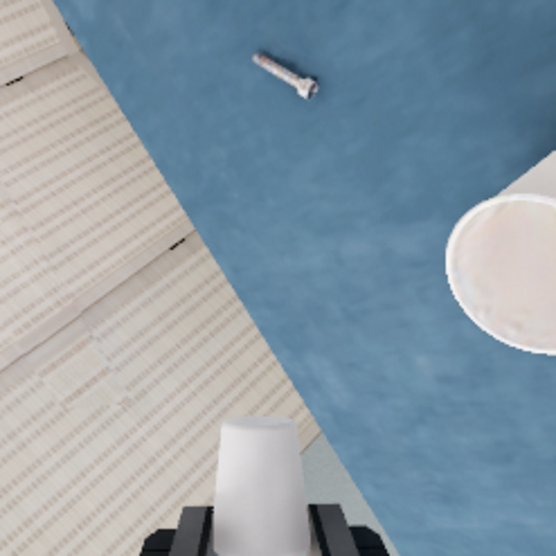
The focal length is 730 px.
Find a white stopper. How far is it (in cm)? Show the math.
Position in the image: (259, 527)
Opposite edges: (216, 488), (303, 488)
Apparent size = 303 − 216 = 87 px
Physical size ≈ 1.7 cm
Depth = focal length × physical size ÷ apparent size = 730 × 1.7 ÷ 87 = 14.3 cm
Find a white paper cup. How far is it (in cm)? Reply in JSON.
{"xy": [552, 239], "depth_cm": 35.7}
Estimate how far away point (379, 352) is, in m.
0.519
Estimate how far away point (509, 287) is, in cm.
34.0
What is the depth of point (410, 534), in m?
0.638
